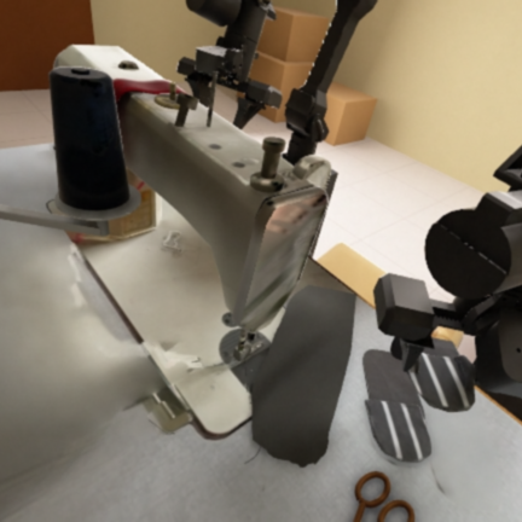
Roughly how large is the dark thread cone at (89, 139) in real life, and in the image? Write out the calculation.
Real size ≈ 13.2 cm
Endpoints: (83, 67), (95, 211)
Size in pixels = √((95 − 83)² + (211 − 67)²) = 144 px
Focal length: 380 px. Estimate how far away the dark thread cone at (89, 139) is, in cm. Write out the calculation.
Depth = focal length × real size ÷ size in pixels = 380 × 13.2 ÷ 144 = 34.8 cm
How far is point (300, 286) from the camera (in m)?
0.572
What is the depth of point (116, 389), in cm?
39.9
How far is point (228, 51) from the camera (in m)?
0.565
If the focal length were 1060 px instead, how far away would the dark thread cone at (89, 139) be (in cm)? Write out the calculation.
Depth = focal length × real size ÷ size in pixels = 1060 × 13.2 ÷ 144 = 97.2 cm
